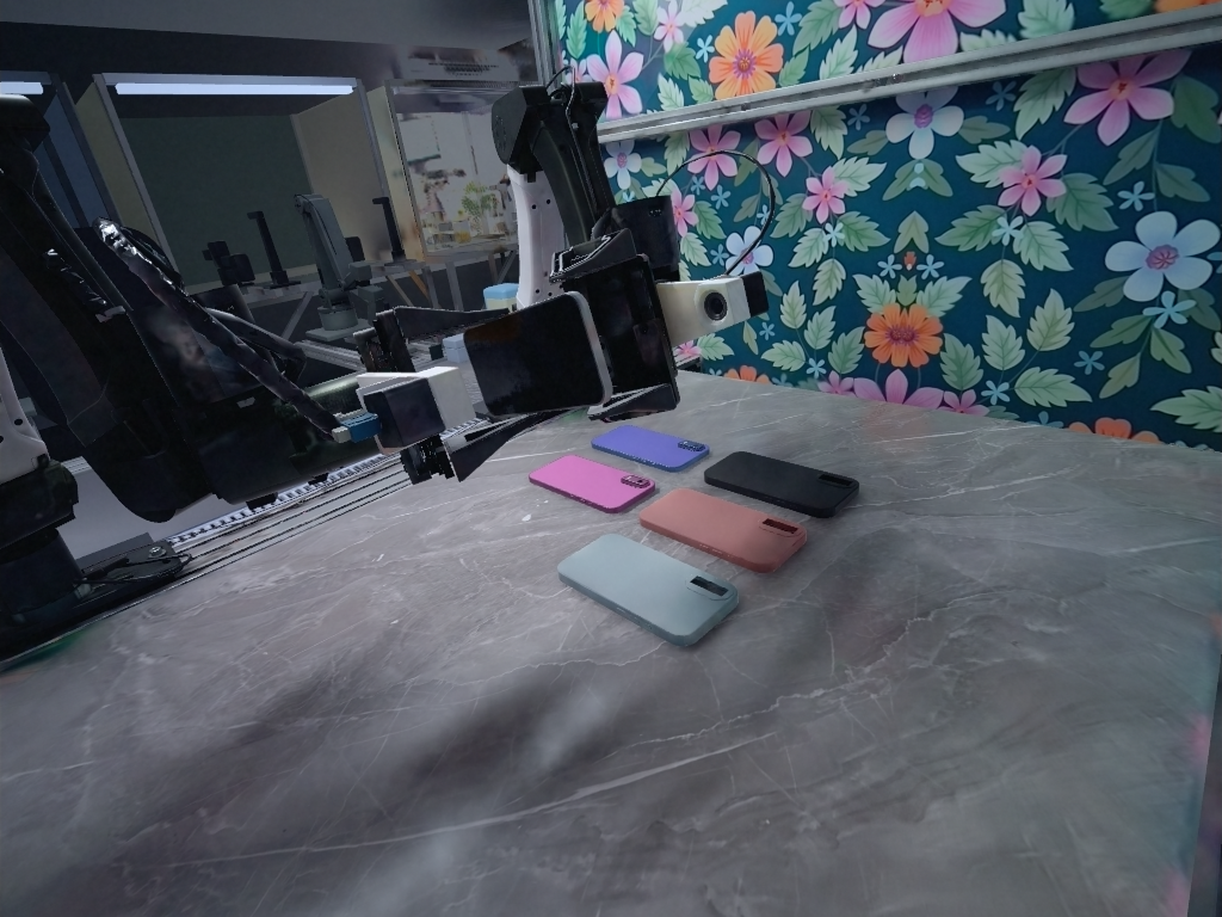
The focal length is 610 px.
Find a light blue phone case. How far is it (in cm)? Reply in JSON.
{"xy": [591, 570], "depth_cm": 52.0}
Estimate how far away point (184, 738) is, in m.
0.414
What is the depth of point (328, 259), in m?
1.380
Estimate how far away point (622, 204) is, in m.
0.522
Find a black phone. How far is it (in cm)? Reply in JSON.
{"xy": [542, 342], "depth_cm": 40.2}
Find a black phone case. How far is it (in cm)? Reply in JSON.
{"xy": [782, 484], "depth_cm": 61.9}
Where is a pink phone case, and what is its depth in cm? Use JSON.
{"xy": [726, 531], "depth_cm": 55.1}
